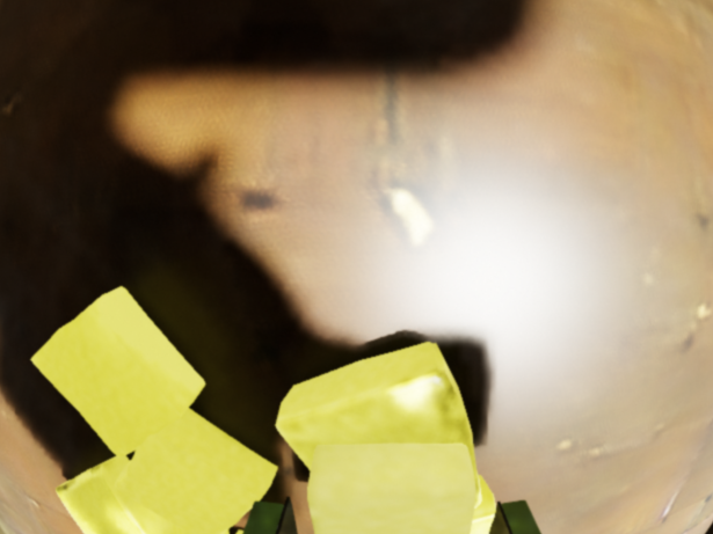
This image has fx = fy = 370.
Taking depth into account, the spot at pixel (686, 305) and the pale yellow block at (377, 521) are 12 centimetres apart.
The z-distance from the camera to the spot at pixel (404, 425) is 8 centimetres.
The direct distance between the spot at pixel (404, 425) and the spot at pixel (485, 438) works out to 4 centimetres.
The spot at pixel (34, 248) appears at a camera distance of 9 centimetres.
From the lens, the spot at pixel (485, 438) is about 10 centimetres away.
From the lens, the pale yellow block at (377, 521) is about 7 centimetres away.
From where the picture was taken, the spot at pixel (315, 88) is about 8 centimetres away.
